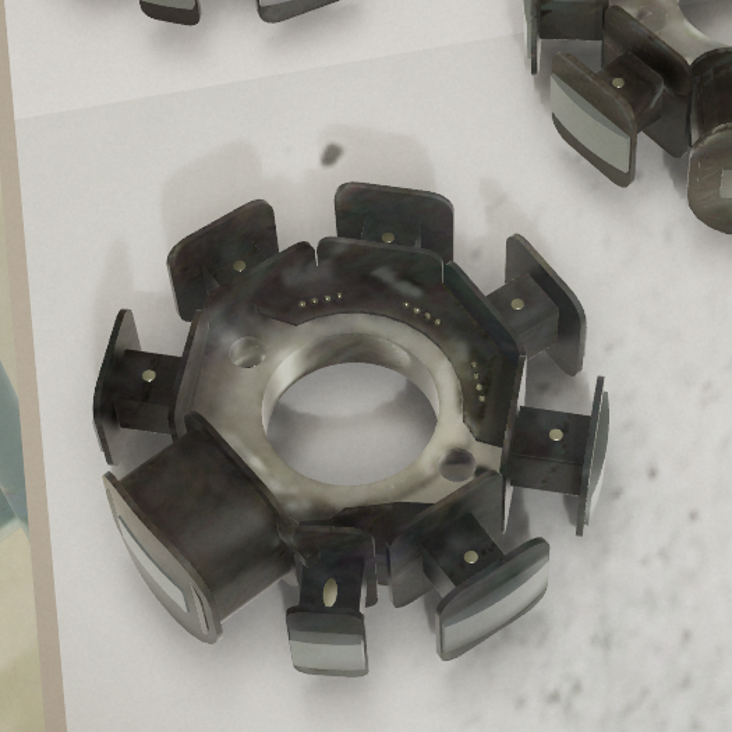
1. what's the real distance point (112, 416) to point (200, 424)
22 millimeters
2. Along the viewing direction, how far away is point (708, 184)?
369 millimeters
3. Could you estimate how far point (275, 370) is from the camera?
352 millimeters
4. What distance is there between point (395, 526) and point (275, 370)?
36 millimeters
5. How far is point (313, 614) from where the picture was taken?
321 millimeters
6. How far back from the lens is point (112, 416)?
353 millimeters
